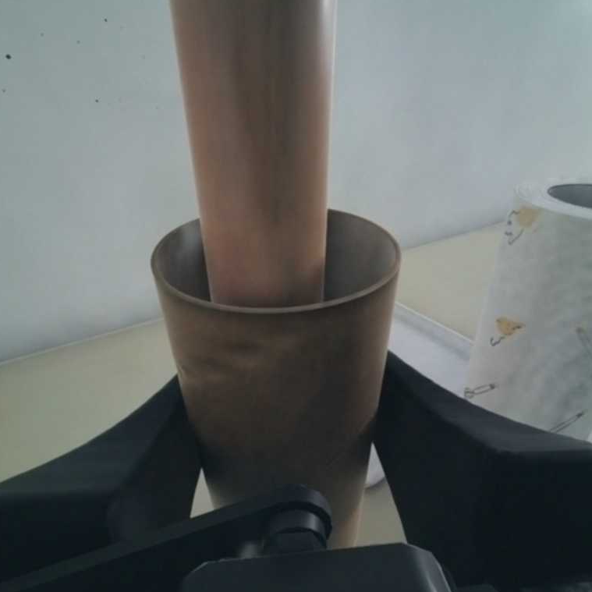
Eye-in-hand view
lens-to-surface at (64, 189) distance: 40.3 centimeters
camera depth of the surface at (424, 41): 53.5 centimeters
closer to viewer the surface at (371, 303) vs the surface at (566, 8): the surface at (371, 303)
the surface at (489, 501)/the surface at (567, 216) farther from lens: the surface at (567, 216)
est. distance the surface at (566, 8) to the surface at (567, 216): 74.5 centimeters
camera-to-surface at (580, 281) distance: 17.6 centimeters
